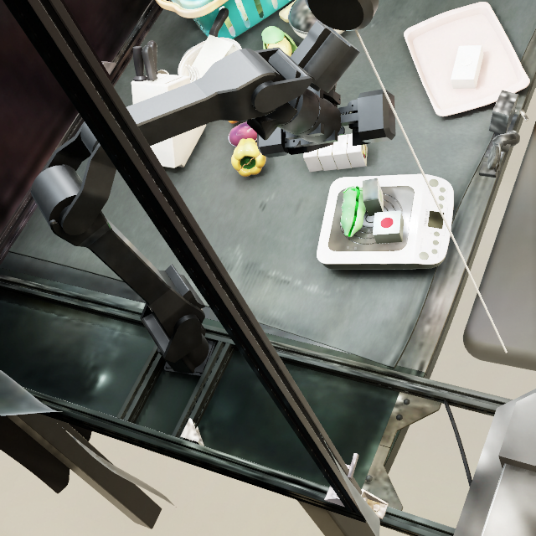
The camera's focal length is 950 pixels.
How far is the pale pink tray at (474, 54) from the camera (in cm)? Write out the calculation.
Physical span ≈ 14.9 cm
Edges: (420, 78), (509, 39)
Apparent span = √((509 - 420)² + (78 - 39)²) = 97 px
Depth = focal length · physical span / apparent span = 950 · 14.9 / 97 = 145.9 cm
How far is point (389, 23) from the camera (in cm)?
161.7
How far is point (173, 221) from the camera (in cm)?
67.5
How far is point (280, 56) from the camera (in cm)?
110.8
